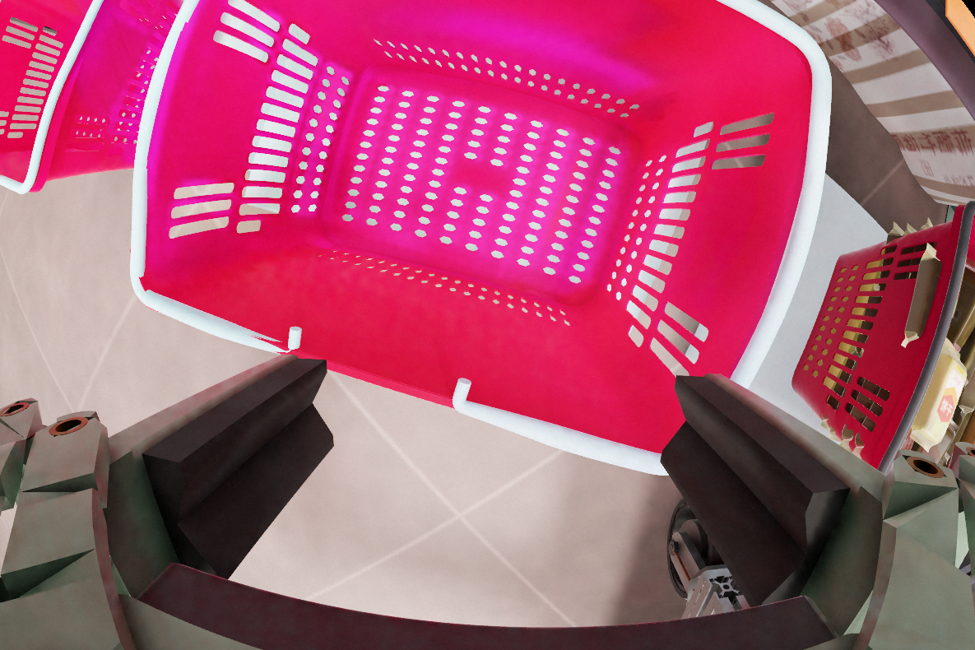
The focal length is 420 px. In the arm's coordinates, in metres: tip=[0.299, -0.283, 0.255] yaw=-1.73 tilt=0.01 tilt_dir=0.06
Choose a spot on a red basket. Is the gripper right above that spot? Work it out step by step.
Red basket: pixel (905, 375)
Spot straight below the gripper: (503, 294)
Error right in the picture ≈ 0.314 m
Error up in the picture ≈ -0.015 m
Picture right, in the arm's axes = (cos(yaw), sin(yaw)) = (cos(-1.73), sin(-1.73)) = (-0.159, -0.987)
Picture up, in the arm's axes = (-sin(yaw), cos(yaw)) = (0.987, -0.159)
Move = error right * picture right + error up * picture up = 0.314 * (-0.159, -0.987) + (-0.015) * (0.987, -0.159) = (-0.065, -0.308) m
Goal = tip + move = (0.299, -0.283) + (-0.065, -0.308) = (0.234, -0.591) m
Distance to move = sqrt((-0.065)^2 + (-0.308)^2) = 0.315 m
Lined up (within 0.02 m)? 0.315 >= 0.02, so no
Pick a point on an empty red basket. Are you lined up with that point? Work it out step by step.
Empty red basket: pixel (226, 290)
Spot straight below the gripper: (503, 294)
Error right in the picture ≈ -0.178 m
Error up in the picture ≈ 0.013 m
Picture right, in the arm's axes = (cos(yaw), sin(yaw)) = (cos(-1.73), sin(-1.73)) = (-0.159, -0.987)
Picture up, in the arm's axes = (-sin(yaw), cos(yaw)) = (0.987, -0.159)
Move = error right * picture right + error up * picture up = -0.178 * (-0.159, -0.987) + 0.013 * (0.987, -0.159) = (0.041, 0.174) m
Goal = tip + move = (0.299, -0.283) + (0.041, 0.174) = (0.340, -0.109) m
Distance to move = sqrt(0.041^2 + 0.174^2) = 0.179 m
Lined up (within 0.02 m)? 0.179 >= 0.02, so no
